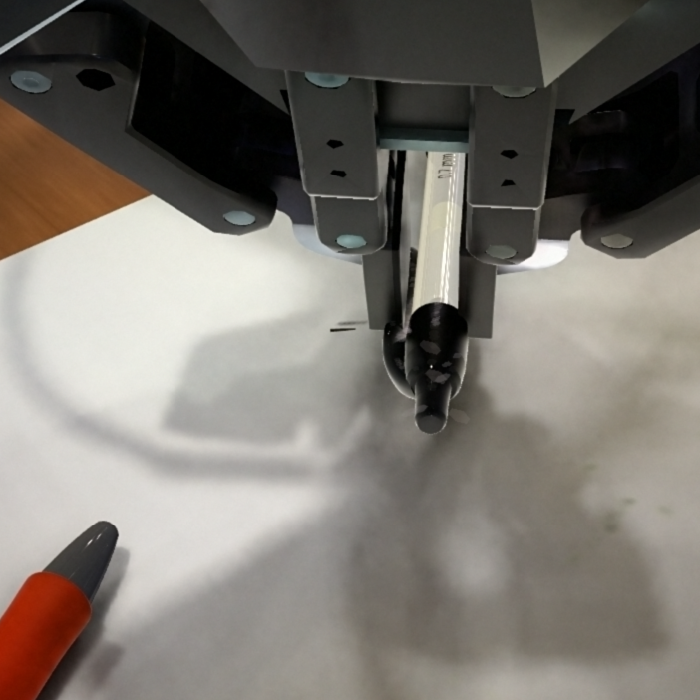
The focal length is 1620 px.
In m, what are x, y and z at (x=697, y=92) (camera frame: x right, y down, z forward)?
(0.053, -0.040, 0.249)

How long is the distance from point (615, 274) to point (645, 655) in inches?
3.96

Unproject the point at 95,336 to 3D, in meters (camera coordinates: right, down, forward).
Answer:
(-0.051, -0.003, 0.322)

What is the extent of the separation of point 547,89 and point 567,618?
9.4 centimetres

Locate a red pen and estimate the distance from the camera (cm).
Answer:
(34, 646), 24.9 cm

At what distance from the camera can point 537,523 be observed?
283 millimetres

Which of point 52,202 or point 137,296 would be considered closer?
point 137,296

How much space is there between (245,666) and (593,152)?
0.331 ft

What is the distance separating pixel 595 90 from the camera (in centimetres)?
22.9

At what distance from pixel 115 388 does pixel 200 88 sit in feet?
0.224

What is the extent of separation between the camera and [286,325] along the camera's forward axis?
0.324 metres

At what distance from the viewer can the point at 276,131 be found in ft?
0.888

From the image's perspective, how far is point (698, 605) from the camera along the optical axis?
0.268 metres

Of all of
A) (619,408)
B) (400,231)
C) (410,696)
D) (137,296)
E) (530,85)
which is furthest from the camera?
(137,296)

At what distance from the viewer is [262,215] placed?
0.872 feet

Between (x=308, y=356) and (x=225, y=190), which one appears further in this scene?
(x=308, y=356)

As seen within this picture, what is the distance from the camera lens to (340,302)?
330 millimetres

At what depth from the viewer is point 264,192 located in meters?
0.264
